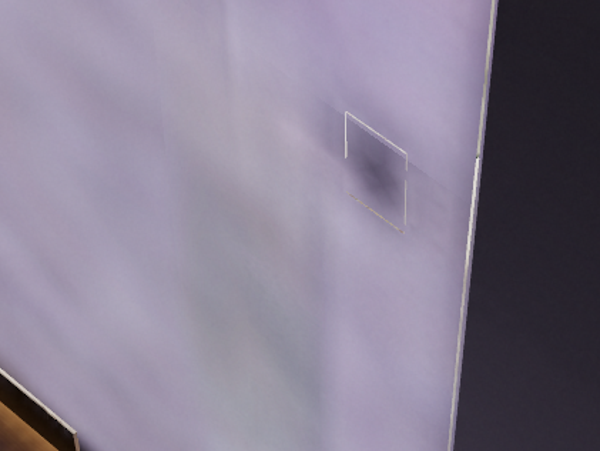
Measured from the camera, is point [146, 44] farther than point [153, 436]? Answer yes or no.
No
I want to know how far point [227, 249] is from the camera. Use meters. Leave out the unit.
2.35
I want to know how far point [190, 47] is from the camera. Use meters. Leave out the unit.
2.12
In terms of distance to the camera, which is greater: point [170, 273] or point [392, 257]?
point [170, 273]
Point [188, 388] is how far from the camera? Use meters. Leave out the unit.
2.69
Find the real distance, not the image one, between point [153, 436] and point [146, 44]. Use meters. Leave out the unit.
0.85
